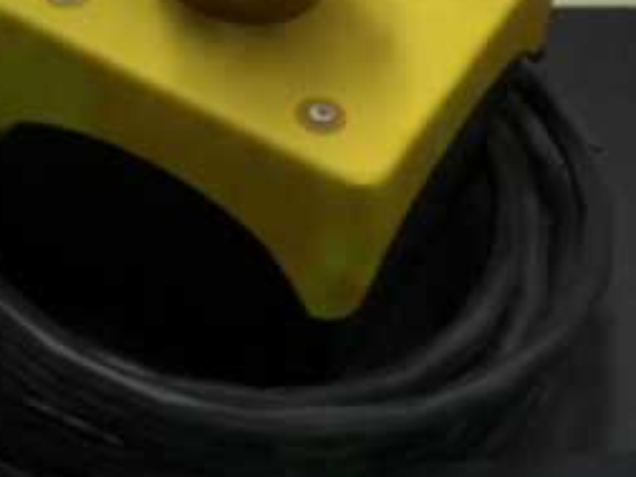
distance the spot at (299, 359) and the yellow emergency stop box located at (203, 6)
Report lengths in centimetres. Number only.

6.5

Work out how far the spot at (218, 256) is from the spot at (506, 79). Report lengths in centimetres. Number only.

7.9

Tell me how far into the scene the spot at (61, 230) sits, measured from the camera. Report lengths in centimetres. Number only.

33.3

which is nearer, the yellow emergency stop box located at (203, 6) or the spot at (506, 79)

yellow emergency stop box located at (203, 6)

